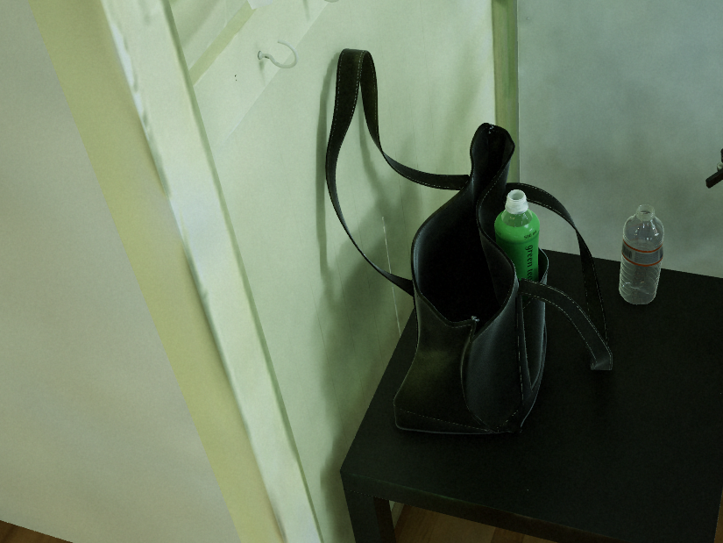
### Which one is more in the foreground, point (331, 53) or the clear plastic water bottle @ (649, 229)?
Point (331, 53)

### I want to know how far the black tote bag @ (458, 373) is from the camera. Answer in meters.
1.47 m

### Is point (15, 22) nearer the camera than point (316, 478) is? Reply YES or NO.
YES

